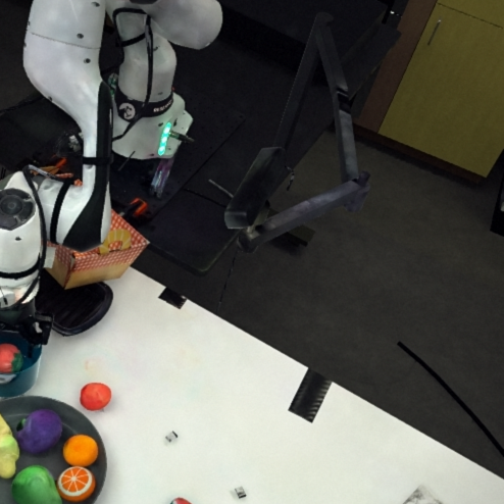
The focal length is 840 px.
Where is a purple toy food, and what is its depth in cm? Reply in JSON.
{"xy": [31, 429], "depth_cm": 135.3}
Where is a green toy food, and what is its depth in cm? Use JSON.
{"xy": [36, 487], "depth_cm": 128.4}
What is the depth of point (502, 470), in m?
2.472
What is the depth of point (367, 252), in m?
2.997
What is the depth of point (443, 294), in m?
2.923
